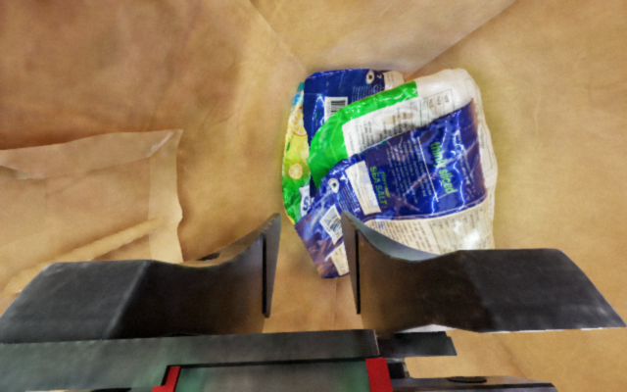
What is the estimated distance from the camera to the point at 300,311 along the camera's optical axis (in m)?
0.163

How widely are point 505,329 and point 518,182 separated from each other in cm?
19.7

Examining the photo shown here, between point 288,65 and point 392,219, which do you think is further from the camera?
point 392,219

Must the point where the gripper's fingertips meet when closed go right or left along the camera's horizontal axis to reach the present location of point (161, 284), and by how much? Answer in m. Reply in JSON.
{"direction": "left", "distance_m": 0.028}

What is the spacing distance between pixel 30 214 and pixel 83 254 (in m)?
0.019

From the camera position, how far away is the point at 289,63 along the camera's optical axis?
118mm

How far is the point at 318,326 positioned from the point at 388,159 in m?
0.152

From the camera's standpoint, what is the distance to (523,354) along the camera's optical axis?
0.395ft

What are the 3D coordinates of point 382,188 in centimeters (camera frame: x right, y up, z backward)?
(6.1, 0.7, -16.8)

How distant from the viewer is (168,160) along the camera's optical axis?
7.4 cm

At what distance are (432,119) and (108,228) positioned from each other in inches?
7.56

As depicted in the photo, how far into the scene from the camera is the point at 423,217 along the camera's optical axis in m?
0.153

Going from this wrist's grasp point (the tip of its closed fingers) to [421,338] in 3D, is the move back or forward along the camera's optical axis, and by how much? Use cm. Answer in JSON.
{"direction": "back", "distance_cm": 7.7}

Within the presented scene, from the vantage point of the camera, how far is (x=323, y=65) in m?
0.153

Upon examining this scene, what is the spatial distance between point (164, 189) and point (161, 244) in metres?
0.027

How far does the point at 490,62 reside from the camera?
0.440 ft

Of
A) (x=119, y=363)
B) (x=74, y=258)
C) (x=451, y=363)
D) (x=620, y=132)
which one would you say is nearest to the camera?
(x=119, y=363)

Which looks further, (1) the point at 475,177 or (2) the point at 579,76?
(1) the point at 475,177

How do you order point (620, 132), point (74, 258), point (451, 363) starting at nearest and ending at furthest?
point (74, 258)
point (620, 132)
point (451, 363)

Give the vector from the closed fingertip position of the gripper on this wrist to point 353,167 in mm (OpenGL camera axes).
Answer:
(39, 37, -35)

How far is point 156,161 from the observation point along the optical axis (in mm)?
68

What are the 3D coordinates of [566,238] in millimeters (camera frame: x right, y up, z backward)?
(177, -30, -132)

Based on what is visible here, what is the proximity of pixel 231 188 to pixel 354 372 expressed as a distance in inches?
4.62

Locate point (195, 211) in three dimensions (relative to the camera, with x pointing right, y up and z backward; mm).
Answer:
(-63, -8, -101)

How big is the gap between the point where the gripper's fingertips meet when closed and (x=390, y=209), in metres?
0.077

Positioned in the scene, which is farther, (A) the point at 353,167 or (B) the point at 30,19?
(A) the point at 353,167

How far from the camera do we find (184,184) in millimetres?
89
